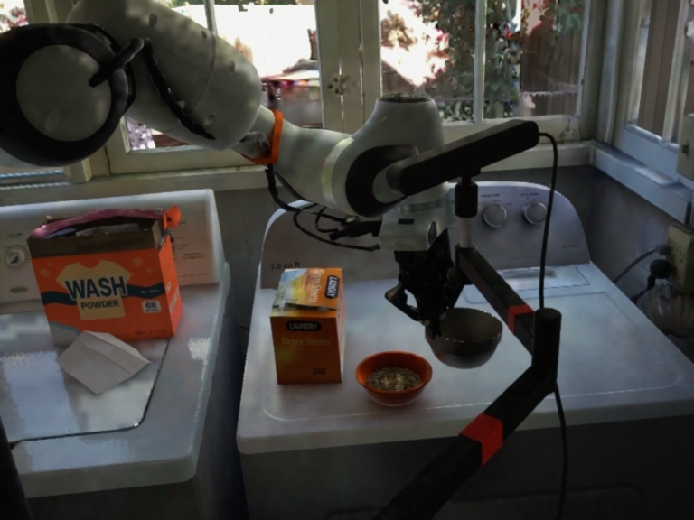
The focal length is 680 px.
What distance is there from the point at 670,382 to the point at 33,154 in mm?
957

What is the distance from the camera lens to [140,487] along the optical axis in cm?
96.9

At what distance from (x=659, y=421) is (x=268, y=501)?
1.968 ft

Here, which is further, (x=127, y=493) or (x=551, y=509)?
(x=551, y=509)

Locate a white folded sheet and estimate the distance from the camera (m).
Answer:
(87, 355), 1.199 m

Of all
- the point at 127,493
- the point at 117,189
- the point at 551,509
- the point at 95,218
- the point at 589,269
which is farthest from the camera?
the point at 117,189

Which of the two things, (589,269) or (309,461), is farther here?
(589,269)

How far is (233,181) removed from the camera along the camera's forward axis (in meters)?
1.661

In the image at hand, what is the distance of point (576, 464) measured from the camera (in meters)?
1.040

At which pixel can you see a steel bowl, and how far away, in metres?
(453, 348), 0.975 metres

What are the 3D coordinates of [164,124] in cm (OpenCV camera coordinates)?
(-17.1, -12.7, 63.3)

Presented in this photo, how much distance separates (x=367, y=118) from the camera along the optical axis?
1.671 m

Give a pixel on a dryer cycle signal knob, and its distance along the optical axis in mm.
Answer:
(535, 218), 1452 mm

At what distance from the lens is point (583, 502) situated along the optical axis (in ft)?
3.475

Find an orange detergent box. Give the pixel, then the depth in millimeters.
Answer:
[140,278], 1216 millimeters

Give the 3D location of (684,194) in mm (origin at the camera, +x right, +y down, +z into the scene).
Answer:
(648, -126, 1306)

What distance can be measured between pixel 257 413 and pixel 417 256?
0.358m

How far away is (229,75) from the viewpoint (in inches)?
24.98

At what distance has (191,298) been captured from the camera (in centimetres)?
142.0

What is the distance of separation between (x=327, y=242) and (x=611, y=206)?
3.305ft

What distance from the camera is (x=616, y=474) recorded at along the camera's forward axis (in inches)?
41.48
